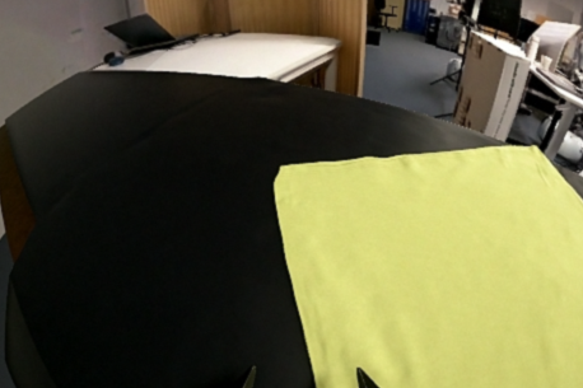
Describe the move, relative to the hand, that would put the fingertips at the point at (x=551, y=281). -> 25 centimetres to the right, then 0 centimetres up, then 6 centimetres forward
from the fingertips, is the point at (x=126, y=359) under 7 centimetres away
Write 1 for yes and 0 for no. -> 0
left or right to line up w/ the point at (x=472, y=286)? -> right
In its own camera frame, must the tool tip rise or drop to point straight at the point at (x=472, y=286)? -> up
